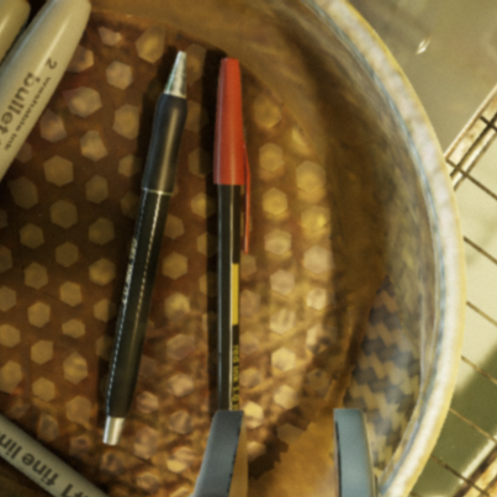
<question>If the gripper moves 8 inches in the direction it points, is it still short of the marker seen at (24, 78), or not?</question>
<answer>no</answer>
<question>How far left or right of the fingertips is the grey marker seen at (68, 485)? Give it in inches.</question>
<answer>left 3.4 inches</answer>
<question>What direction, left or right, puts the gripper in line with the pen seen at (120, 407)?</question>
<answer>left</answer>
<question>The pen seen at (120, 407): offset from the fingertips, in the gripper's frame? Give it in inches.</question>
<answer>left 2.6 inches, down 1.9 inches, forward 3.3 inches</answer>
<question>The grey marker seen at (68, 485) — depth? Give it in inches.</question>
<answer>10.1 inches</answer>
